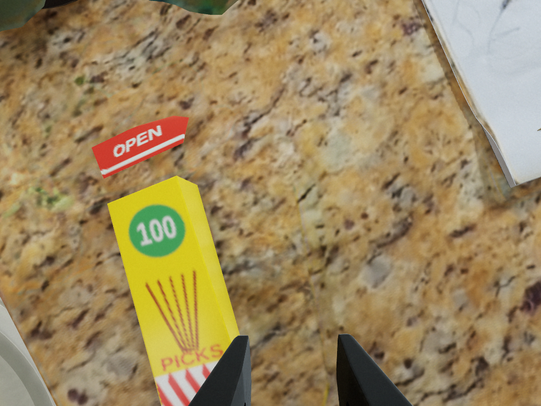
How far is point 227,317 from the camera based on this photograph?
157 millimetres

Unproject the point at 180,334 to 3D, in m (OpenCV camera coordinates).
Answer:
(-0.031, 0.045, 0.142)

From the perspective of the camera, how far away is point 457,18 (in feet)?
0.577

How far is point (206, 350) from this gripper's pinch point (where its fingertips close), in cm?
4.9

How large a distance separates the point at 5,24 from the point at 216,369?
0.087m

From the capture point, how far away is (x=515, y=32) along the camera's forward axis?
0.174 metres

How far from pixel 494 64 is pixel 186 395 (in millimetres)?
176

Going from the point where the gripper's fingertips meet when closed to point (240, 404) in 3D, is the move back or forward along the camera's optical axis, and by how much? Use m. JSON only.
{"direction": "back", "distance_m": 0.023}

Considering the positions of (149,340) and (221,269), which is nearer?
(149,340)

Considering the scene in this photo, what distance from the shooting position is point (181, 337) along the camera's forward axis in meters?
0.142

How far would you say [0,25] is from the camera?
3.60 inches

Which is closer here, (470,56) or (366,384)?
(366,384)

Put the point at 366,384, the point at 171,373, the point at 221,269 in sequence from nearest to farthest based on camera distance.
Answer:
the point at 366,384 < the point at 171,373 < the point at 221,269

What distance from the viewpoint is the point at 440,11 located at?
17.6 centimetres

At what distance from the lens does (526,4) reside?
0.176 metres

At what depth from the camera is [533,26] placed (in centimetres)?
17.5

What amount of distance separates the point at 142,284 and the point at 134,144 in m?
0.050

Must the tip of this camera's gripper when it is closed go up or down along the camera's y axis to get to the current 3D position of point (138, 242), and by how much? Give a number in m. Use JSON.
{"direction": "up", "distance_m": 0.024}

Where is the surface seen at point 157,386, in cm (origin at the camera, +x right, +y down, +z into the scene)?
(-3.8, 6.2, 14.1)

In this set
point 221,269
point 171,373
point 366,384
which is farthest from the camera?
point 221,269

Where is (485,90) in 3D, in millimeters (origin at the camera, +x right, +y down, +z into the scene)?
(90, -47, 173)

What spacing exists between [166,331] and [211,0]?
10.5 centimetres

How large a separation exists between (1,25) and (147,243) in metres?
0.078

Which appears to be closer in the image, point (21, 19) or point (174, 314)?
point (21, 19)

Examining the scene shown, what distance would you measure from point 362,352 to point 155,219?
0.087m

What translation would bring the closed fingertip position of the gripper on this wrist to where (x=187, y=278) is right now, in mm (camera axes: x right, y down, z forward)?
(-34, -11, 41)

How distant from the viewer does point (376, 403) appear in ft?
0.227
